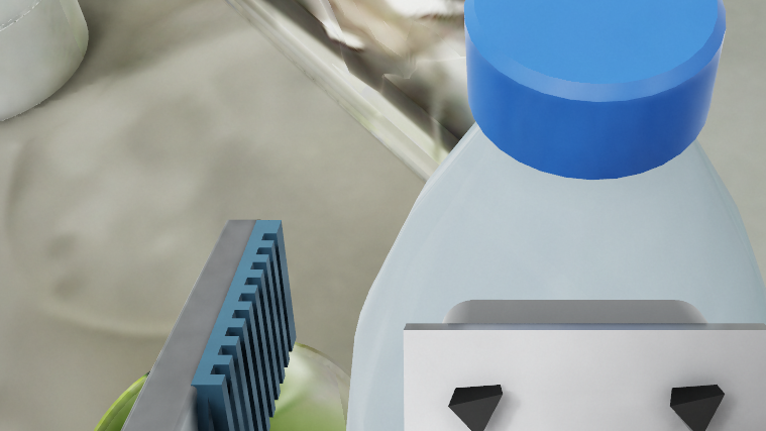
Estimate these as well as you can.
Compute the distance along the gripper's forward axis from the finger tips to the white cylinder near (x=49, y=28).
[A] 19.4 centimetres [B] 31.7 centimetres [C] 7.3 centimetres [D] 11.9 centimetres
[B] 31.7 centimetres
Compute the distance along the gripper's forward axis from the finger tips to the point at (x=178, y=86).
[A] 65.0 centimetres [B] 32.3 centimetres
[B] 32.3 centimetres
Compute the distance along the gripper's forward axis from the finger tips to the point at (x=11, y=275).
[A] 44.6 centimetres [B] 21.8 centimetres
[B] 21.8 centimetres
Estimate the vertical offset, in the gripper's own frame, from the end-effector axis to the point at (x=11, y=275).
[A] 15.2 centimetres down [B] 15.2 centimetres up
[A] 15.2 centimetres down
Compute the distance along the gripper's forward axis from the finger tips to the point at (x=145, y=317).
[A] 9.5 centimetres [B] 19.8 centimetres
[B] 19.8 centimetres
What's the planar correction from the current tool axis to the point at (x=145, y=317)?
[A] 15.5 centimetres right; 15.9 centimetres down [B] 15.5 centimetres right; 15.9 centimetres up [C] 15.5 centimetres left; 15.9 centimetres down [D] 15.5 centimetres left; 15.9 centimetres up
[C] 15.5 centimetres left; 15.9 centimetres down
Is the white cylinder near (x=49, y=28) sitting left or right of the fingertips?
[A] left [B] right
[A] left
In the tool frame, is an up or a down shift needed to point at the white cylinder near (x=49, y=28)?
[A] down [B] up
[A] down
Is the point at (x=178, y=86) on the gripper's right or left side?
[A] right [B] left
[B] left
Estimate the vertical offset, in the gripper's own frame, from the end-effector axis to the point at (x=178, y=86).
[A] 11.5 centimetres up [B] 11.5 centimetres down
[B] 11.5 centimetres down
